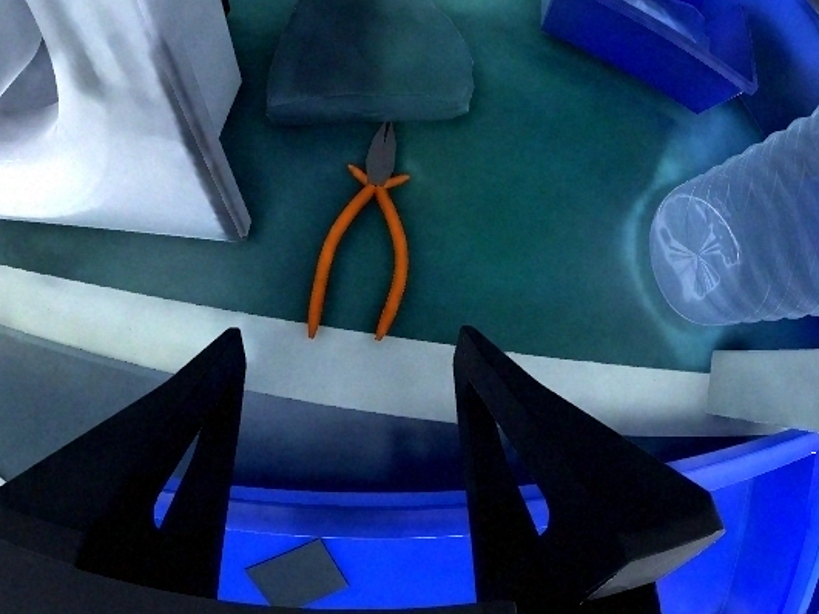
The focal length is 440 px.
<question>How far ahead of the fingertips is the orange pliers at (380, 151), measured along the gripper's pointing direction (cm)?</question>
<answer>12.2 cm</answer>
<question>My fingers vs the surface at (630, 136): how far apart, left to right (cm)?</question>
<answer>16.2 cm to the right</answer>
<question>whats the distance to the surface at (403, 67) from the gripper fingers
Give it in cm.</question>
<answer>14.5 cm</answer>
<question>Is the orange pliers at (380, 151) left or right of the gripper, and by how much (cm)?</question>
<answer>1.4 cm to the right</answer>
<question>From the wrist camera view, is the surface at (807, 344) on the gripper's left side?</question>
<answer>No</answer>
